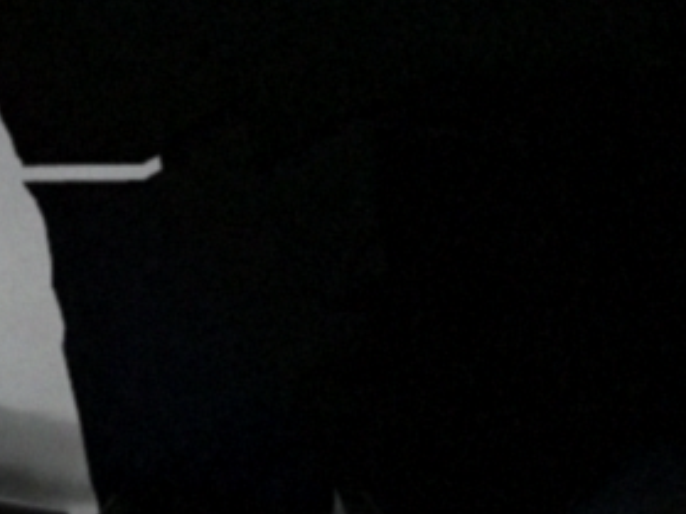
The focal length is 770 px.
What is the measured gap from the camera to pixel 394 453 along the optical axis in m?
0.106

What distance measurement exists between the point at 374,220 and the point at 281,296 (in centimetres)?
1.4

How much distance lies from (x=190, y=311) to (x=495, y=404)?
0.142 feet

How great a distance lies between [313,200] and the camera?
0.275 ft

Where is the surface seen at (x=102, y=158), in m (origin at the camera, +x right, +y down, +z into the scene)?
(-0.026, -0.011, 0.081)

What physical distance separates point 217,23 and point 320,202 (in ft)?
0.078

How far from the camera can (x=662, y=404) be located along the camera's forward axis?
0.109 metres

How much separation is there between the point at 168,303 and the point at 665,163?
0.063 m

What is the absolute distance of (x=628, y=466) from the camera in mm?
113

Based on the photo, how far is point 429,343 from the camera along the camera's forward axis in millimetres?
98

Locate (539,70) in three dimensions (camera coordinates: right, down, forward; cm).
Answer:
(2.3, -2.1, 8.4)

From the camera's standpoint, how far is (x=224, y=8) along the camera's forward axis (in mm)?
84

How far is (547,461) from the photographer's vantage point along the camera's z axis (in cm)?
11.0

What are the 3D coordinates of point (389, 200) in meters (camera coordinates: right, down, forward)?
(0.005, -0.006, 0.089)

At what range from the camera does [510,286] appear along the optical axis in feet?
0.311

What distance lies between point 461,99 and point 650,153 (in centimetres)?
2.8

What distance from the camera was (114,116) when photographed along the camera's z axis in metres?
0.080
